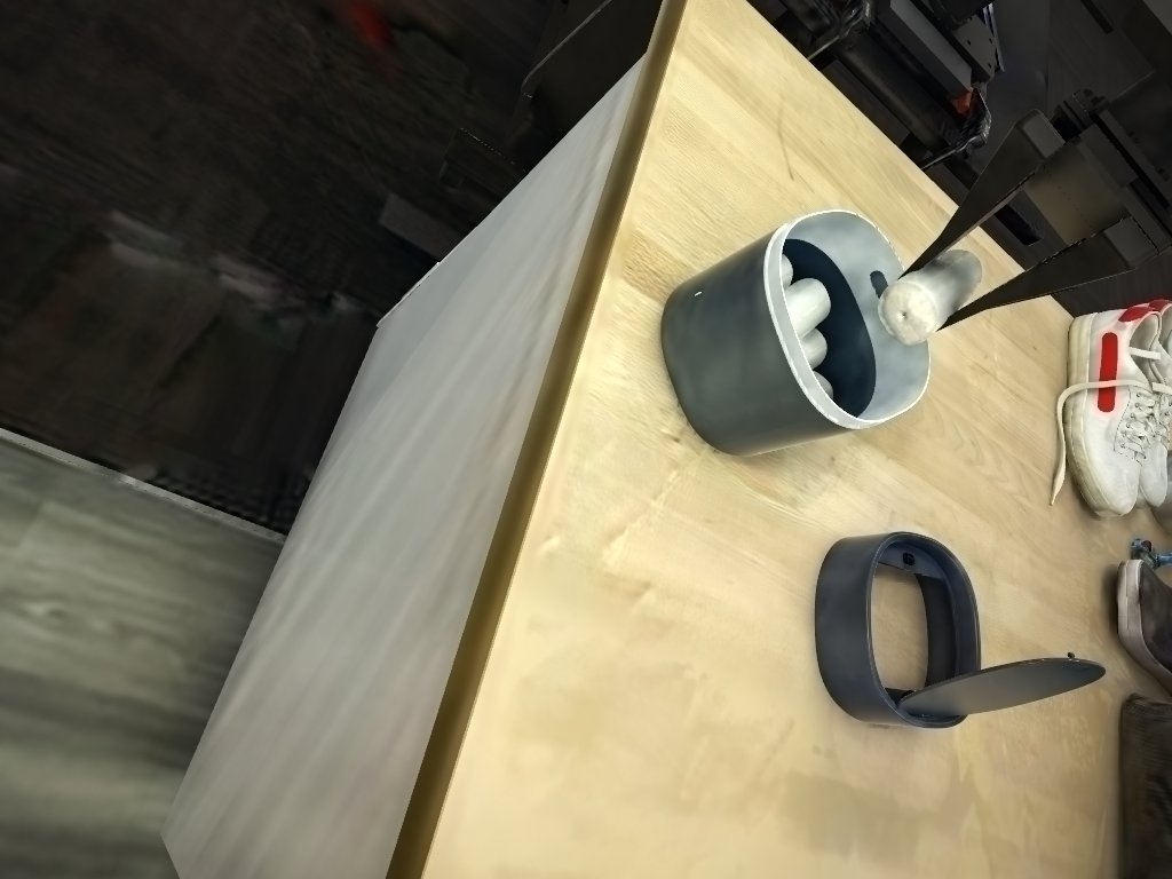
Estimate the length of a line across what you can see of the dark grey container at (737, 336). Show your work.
Physical size ~ 12.3 cm
Edge pixels: (709, 266), (783, 448)
Apparent size = sqrt((783 - 709)**2 + (448 - 266)**2) = 196 px
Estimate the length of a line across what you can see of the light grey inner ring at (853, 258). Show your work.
Physical size ~ 13.5 cm
Edge pixels: (812, 214), (880, 423)
Apparent size = sqrt((880 - 812)**2 + (423 - 214)**2) = 220 px
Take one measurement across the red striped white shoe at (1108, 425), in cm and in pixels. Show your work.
Physical size ~ 12.6 cm
Edge pixels: (1083, 498), (1122, 385)
Apparent size = sqrt((1122 - 1083)**2 + (498 - 385)**2) = 120 px
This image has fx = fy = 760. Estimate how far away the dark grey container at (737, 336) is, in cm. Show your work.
Depth = focal length * physical size / apparent size = 760 * 12.3 / 196 = 47.7 cm
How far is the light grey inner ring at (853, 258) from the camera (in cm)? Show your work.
Depth = focal length * physical size / apparent size = 760 * 13.5 / 220 = 46.6 cm
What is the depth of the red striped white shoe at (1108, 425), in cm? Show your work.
Depth = focal length * physical size / apparent size = 760 * 12.6 / 120 = 79.8 cm
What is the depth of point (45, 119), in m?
1.10
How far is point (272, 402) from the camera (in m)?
1.20
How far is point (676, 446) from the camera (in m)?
0.49
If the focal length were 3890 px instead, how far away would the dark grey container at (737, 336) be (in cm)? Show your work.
Depth = focal length * physical size / apparent size = 3890 * 12.3 / 196 = 244.1 cm
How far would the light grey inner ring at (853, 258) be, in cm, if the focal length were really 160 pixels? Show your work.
Depth = focal length * physical size / apparent size = 160 * 13.5 / 220 = 9.8 cm
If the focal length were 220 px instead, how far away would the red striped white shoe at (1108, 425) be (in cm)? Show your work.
Depth = focal length * physical size / apparent size = 220 * 12.6 / 120 = 23.1 cm
